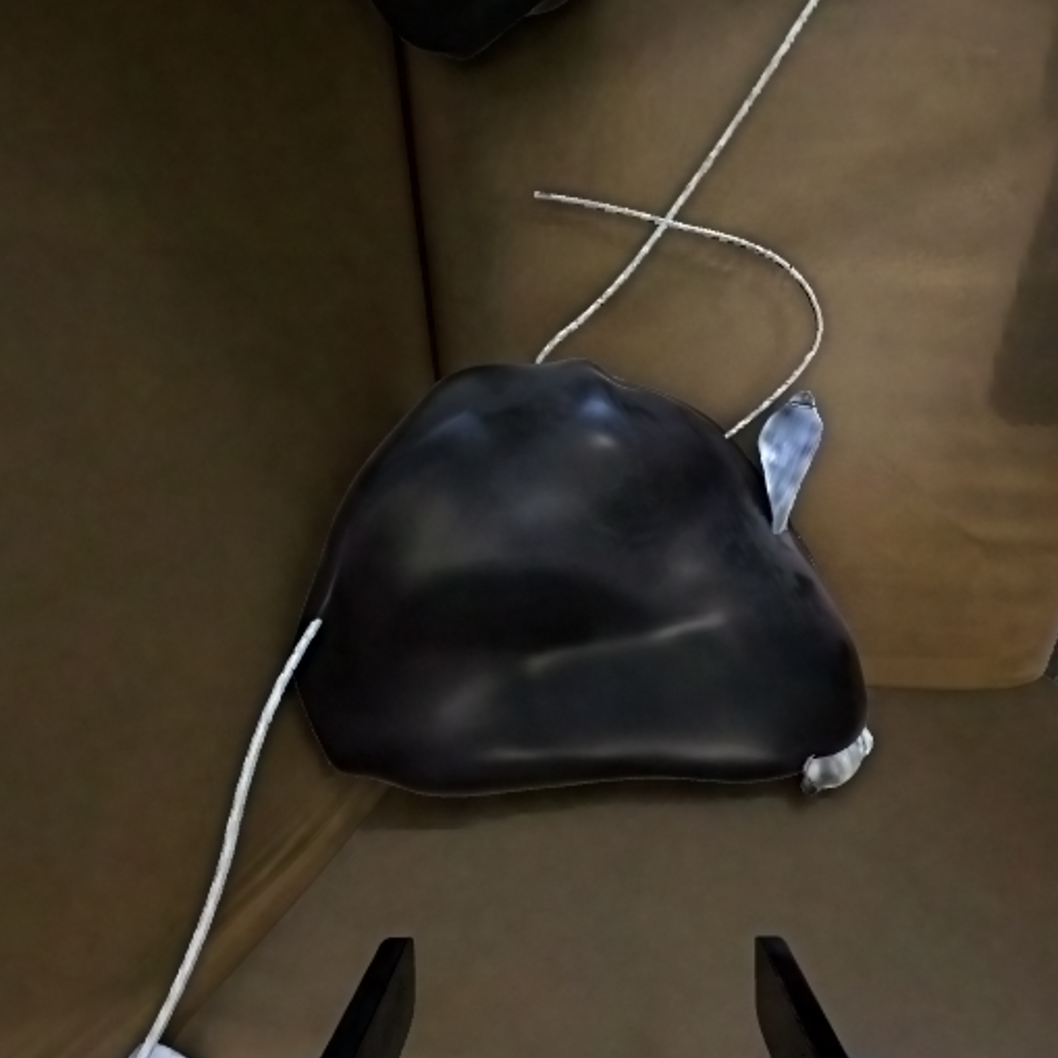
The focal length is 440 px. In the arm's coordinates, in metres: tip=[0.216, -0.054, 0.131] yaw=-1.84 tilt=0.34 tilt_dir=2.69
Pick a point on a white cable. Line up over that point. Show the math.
White cable: pixel (163, 1019)
Where the gripper would land: (603, 650)
Offset right in the image ≈ -0.144 m
Offset up in the image ≈ -0.058 m
Image right, in the arm's axes = (cos(yaw), sin(yaw)) = (cos(-1.84), sin(-1.84)) = (-0.266, -0.964)
Image up, in the arm's axes = (-sin(yaw), cos(yaw)) = (0.964, -0.266)
Move = offset right · image right + offset up · image up = -0.144 · (-0.266, -0.964) + (-0.058) · (0.964, -0.266) = (-0.018, 0.154) m
Target = tip + move = (0.216, -0.054) + (-0.018, 0.154) = (0.198, 0.100) m
Distance to move = √((-0.018)² + 0.154²) = 0.155 m
Lined up before moving (within 0.02 m)? 0.155 ≥ 0.02, so no
